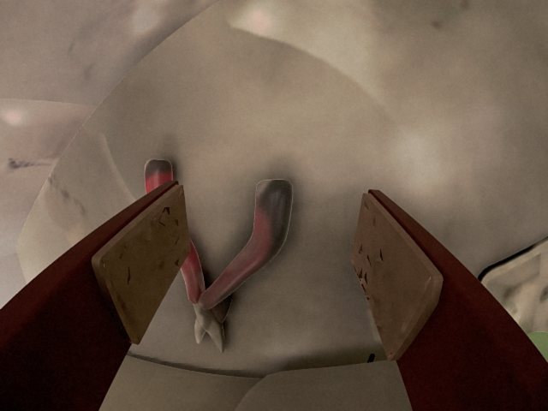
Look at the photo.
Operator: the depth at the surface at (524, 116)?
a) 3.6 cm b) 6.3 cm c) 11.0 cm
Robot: b
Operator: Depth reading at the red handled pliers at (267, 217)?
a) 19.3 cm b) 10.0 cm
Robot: b
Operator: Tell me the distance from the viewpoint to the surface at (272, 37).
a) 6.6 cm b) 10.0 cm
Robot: b
